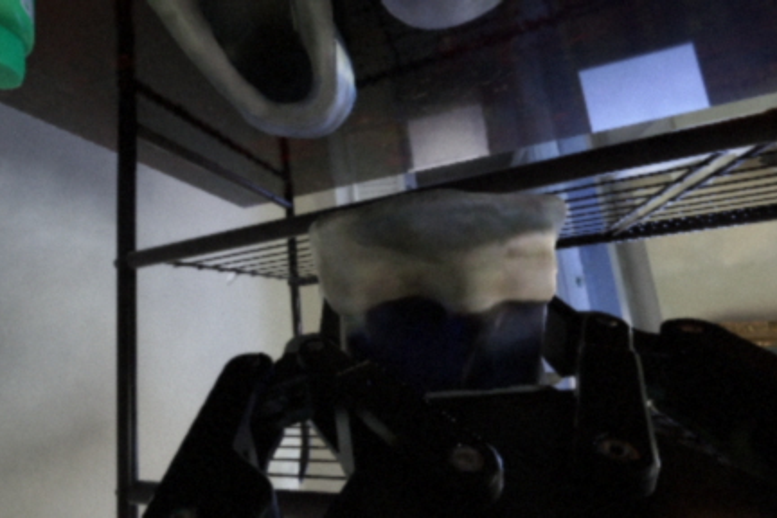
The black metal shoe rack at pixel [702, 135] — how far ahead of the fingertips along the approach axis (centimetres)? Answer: Along the tool axis, the black metal shoe rack sits beyond the tool tip by 2.8 cm.
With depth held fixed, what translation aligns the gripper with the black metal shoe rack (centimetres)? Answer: In its own frame, the gripper should go toward the black metal shoe rack by 12.7 cm to the right and 6.9 cm up.
